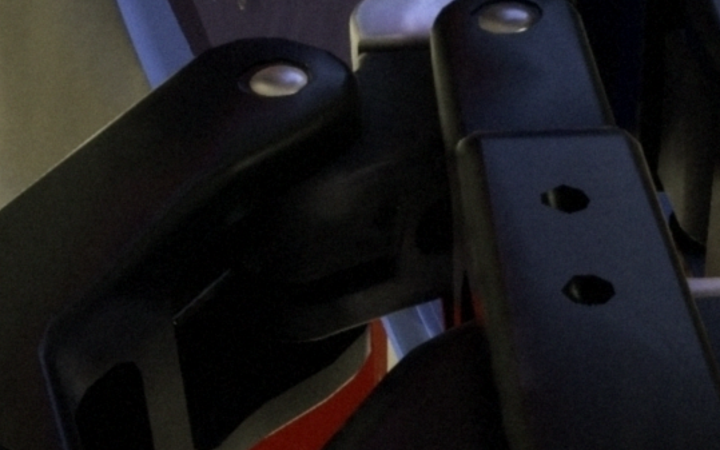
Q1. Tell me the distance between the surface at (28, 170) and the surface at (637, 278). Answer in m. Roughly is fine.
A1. They're about 0.15 metres apart.

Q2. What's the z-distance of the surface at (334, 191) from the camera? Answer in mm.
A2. 121 millimetres or so.

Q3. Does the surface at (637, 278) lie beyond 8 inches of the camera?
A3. nope

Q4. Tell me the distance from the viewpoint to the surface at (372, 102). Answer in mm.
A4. Roughly 128 millimetres from the viewpoint.

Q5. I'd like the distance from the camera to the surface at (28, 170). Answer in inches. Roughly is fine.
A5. About 9 inches from the camera.

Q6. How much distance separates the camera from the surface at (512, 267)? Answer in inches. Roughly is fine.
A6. It's roughly 4 inches from the lens.

